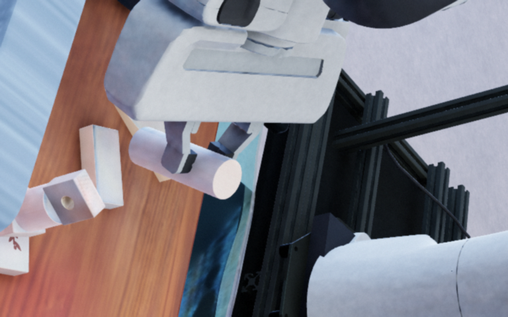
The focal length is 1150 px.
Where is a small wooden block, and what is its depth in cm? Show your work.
Position in the image: (68, 191)
Edges: (62, 175), (86, 219)
Apparent span = √((86 - 62)² + (219 - 175)²) = 50 px
Real span ≈ 3.3 cm
Distance = focal length · real span / apparent span = 1150 · 3.3 / 50 = 75.9 cm
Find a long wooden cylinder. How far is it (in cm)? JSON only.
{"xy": [213, 180], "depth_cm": 79.8}
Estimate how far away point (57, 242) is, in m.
0.838
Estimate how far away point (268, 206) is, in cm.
113.5
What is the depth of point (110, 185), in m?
0.876
